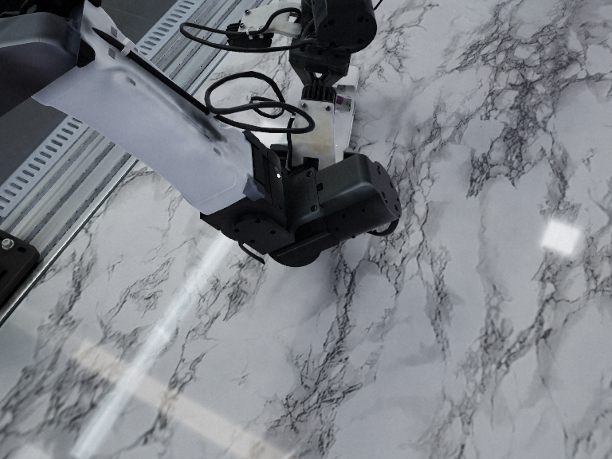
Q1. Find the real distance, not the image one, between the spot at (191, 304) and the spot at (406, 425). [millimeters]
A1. 253 mm

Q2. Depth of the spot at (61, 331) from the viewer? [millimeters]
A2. 676 mm

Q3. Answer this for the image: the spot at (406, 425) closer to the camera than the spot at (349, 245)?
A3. yep

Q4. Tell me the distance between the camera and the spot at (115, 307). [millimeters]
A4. 687 mm

